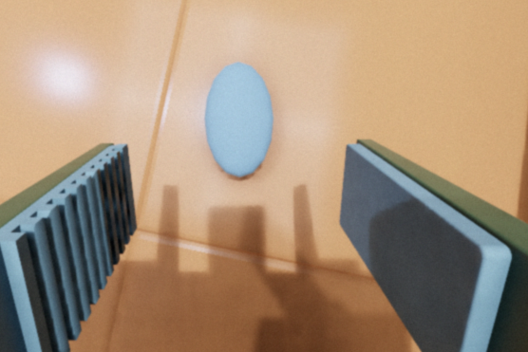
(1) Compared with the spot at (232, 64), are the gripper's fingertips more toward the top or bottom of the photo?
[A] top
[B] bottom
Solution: [B] bottom
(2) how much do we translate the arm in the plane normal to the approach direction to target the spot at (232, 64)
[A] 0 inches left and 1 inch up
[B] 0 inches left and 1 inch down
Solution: [A] 0 inches left and 1 inch up
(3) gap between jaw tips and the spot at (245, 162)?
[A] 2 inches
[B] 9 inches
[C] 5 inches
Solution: [A] 2 inches
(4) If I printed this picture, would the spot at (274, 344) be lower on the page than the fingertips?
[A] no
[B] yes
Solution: [B] yes
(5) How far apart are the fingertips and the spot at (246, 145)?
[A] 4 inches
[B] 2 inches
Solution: [B] 2 inches
